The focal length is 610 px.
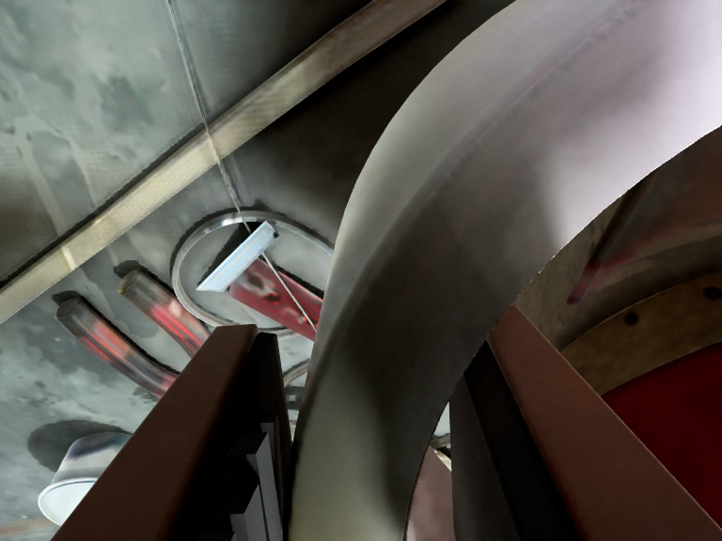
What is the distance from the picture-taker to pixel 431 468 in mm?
89

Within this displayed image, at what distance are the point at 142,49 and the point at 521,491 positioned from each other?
25.3cm

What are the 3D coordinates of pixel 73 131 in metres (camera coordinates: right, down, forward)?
(-0.127, -0.061, 0.271)

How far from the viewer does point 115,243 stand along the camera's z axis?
12.43 inches

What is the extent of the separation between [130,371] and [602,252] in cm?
28.1

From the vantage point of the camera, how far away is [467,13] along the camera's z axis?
240 millimetres

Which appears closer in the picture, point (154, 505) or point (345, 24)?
point (154, 505)

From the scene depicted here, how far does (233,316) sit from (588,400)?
32.7 cm

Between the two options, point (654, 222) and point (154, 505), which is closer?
point (154, 505)

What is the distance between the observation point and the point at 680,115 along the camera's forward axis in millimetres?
34

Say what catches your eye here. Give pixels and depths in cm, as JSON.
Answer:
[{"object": "thin ring", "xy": [211, 318], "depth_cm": 35.0}, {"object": "red handled pliers", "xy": [86, 325], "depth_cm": 33.7}, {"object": "cutter blade", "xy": [218, 283], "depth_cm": 33.0}, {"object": "thin wooden stick", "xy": [366, 36], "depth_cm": 23.8}]

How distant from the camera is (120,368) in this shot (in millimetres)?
360

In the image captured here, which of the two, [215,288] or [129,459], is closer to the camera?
[129,459]

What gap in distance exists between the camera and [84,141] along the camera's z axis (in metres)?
0.274

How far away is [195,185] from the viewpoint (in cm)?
29.2

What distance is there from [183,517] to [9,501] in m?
0.568

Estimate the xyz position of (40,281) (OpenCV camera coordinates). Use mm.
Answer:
(-168, 6, 323)

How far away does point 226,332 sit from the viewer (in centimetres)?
6.0
